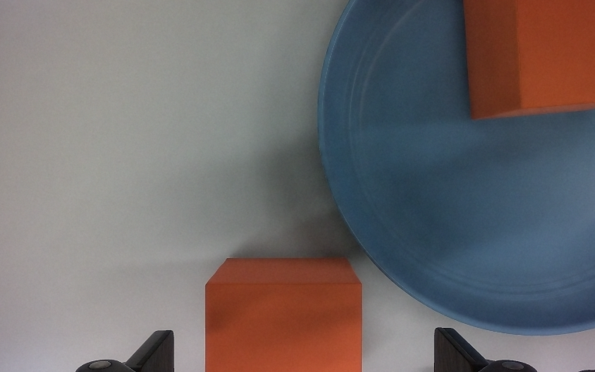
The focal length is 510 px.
which way in the cam pic up or down so the jaws face the surface at x=96, y=56
Answer in a sentence.
Aiming the end effector at the surface at x=96, y=56 requires, in the camera image, a move up.
How far must the end effector move forward until its tips are level with the surface at x=54, y=39? A rough figure will do. Answer in a sentence.
The axial distance from the jaws to the surface at x=54, y=39 is 3 inches.
Relative to the gripper, how far over to the left or right is the surface at x=96, y=56? A rough figure will do. Answer in a sentence.
The lateral move that lines the hand up with the surface at x=96, y=56 is 4 inches to the left.
how much left or right till im lined up with the surface at x=54, y=39
A rough figure will do. Answer in a sentence.
Seen from the wrist camera, the surface at x=54, y=39 is offset from the fingertips by 5 inches to the left.
From the wrist camera, does the surface at x=341, y=18 show up left or right of the gripper? Answer in a sentence.
To grasp the surface at x=341, y=18, the jaws have to slide right.
Checking: how far is the surface at x=96, y=56 from my camera right now? A rough figure will do. Tell me briefly.
The surface at x=96, y=56 is at a depth of 10 inches.
Tell me the along-axis distance from the gripper's tips to the surface at x=341, y=18. A rough figure will do. Answer in a sentence.
The fingertips would come level with the surface at x=341, y=18 after a forward move of 2 inches.
